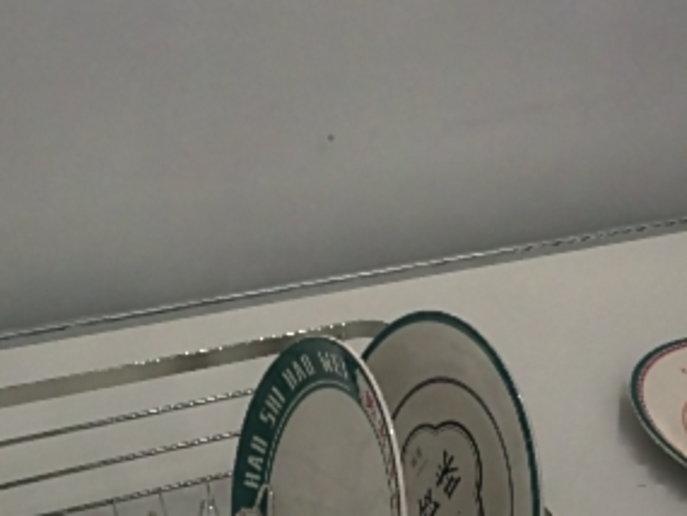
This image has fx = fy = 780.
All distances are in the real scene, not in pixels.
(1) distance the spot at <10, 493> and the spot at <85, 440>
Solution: approximately 0.067 m
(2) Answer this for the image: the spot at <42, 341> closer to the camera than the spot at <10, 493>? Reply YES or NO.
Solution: NO
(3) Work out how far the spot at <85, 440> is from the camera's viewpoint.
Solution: approximately 0.563 m
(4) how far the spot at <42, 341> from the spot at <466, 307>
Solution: approximately 0.396 m
